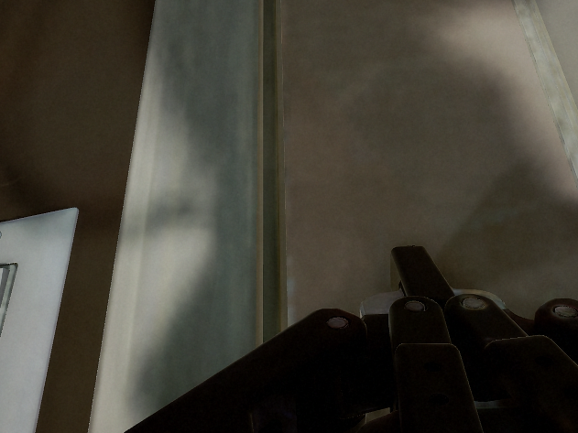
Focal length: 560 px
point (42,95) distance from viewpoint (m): 0.304
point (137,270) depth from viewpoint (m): 0.208
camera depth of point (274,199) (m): 0.223
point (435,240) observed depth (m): 0.182
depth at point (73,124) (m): 0.283
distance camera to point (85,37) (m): 0.320
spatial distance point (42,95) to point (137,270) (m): 0.149
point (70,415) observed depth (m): 0.200
